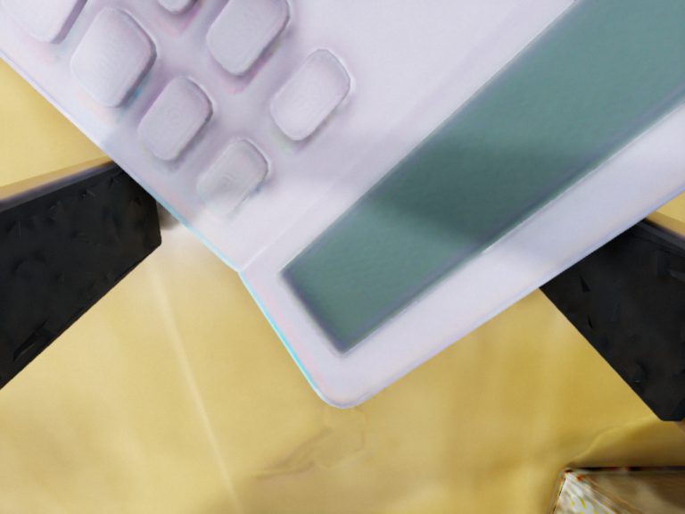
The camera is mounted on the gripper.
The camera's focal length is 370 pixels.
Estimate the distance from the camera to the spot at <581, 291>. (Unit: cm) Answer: 6.9
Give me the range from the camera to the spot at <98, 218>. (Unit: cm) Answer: 6.9
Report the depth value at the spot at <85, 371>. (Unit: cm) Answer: 12.3
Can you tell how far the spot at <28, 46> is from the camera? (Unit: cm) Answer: 6.7
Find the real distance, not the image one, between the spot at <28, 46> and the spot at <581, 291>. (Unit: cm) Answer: 11.0
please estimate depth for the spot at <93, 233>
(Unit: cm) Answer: 6.8
